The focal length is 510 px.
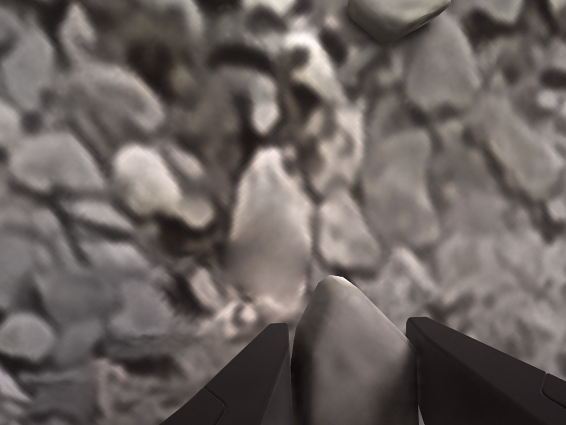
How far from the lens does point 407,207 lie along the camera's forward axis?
0.16m

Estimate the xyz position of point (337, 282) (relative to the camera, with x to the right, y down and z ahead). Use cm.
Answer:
(1.1, 1.4, 10.2)

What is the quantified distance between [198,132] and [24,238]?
61 millimetres

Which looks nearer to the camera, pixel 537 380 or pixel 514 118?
pixel 537 380

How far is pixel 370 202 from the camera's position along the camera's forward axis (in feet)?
0.53

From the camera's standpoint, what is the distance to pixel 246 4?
149 millimetres

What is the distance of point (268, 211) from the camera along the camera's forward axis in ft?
0.51

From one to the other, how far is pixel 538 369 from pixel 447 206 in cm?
9.5

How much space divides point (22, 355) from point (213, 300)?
60 millimetres

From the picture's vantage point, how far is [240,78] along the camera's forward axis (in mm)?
149

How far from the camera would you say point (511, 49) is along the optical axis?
0.549 feet

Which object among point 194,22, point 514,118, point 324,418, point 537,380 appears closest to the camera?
point 537,380

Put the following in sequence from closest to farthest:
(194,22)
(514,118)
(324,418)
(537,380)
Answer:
(537,380) → (324,418) → (194,22) → (514,118)

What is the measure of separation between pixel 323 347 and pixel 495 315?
0.10 meters

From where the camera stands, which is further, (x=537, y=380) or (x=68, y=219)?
(x=68, y=219)

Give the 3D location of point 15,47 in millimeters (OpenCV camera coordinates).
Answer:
(-78, -48, 146)

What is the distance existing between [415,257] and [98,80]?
0.11 m

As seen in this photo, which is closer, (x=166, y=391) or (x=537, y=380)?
(x=537, y=380)

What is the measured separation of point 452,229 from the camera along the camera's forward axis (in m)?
0.17

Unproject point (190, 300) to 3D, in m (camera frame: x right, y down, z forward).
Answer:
(-0.029, 0.028, 0.162)

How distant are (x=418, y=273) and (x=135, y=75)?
0.11 metres

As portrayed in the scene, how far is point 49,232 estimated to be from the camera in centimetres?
15.1

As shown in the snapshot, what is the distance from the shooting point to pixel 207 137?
0.15 m
